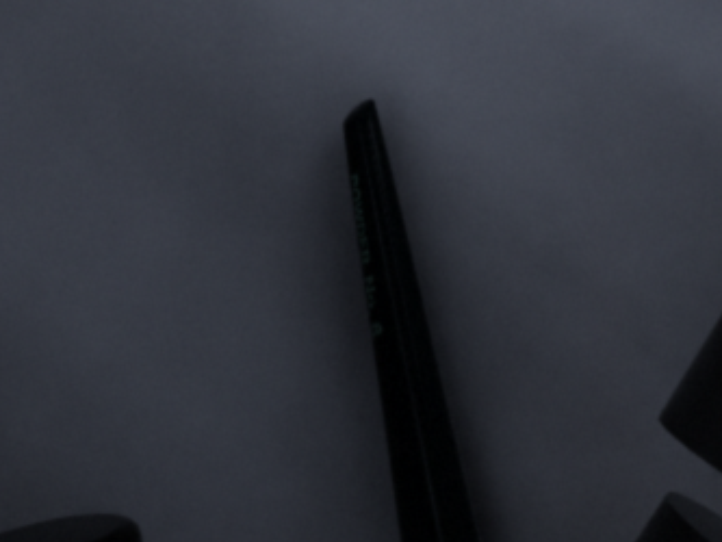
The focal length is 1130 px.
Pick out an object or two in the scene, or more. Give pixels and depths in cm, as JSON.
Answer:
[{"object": "makeup brush", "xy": [419, 426], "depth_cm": 16.6}]

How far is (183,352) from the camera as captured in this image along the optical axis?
0.19m

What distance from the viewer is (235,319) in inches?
7.31

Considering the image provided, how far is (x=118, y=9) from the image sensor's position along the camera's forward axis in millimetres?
197

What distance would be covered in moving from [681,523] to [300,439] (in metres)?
0.09

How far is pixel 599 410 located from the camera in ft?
0.56

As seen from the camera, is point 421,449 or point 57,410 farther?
point 57,410

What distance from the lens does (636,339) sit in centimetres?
17.0

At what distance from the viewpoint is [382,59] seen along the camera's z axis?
0.18 meters

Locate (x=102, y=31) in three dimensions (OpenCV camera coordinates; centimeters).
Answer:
(-4.5, -4.2, 19.7)

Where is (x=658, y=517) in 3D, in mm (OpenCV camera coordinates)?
(28, 23, 108)

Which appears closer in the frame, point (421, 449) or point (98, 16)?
point (421, 449)

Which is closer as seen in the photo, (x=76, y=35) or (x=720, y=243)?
(x=720, y=243)

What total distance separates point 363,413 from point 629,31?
0.07m

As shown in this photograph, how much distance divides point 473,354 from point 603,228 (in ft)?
0.09

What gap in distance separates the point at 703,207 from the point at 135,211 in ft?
0.30

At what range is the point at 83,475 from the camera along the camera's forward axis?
189 millimetres

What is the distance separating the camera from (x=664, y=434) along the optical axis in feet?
0.55
